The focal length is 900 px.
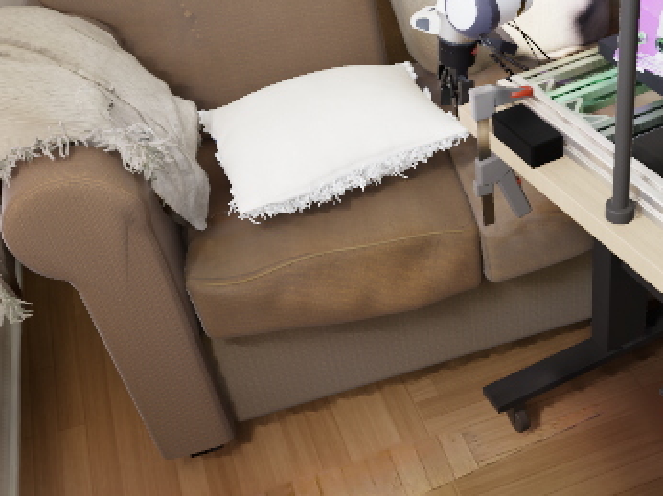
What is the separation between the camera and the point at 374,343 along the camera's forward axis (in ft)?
6.096

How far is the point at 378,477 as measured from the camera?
5.887ft

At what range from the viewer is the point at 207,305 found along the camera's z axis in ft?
5.437

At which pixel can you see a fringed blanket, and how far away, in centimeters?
(35,102), 163.7 centimeters

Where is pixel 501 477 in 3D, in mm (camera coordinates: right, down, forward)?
(336, 459, 1734)

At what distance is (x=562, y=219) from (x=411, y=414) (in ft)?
1.820

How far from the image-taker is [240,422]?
198.9cm

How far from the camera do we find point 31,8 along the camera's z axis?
1889mm

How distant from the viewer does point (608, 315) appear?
1742 mm

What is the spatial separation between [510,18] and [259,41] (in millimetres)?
618

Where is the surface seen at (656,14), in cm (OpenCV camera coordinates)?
(46.9, -33.8, 128.4)

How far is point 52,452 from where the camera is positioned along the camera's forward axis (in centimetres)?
202.1

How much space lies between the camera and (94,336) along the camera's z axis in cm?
231.1
